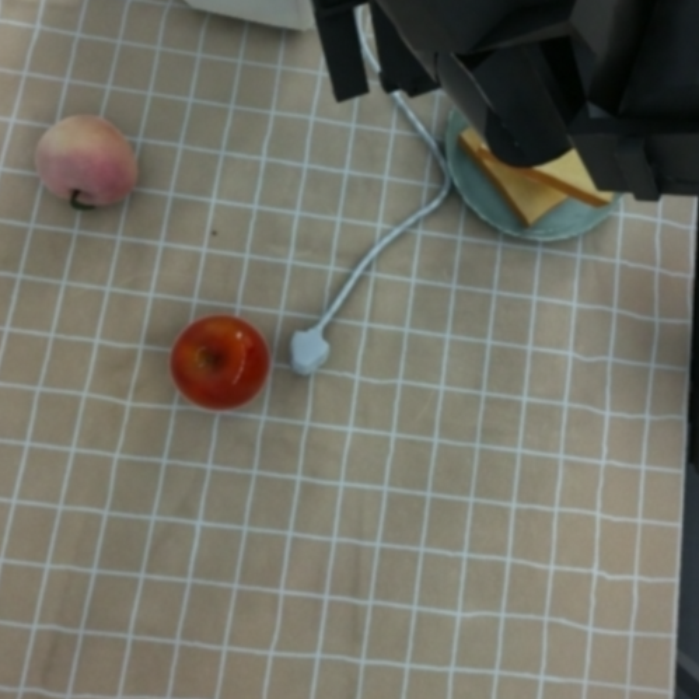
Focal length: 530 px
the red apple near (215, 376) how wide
0.076 meters
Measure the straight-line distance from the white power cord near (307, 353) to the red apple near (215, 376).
0.077 meters
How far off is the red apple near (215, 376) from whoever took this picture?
0.405 meters
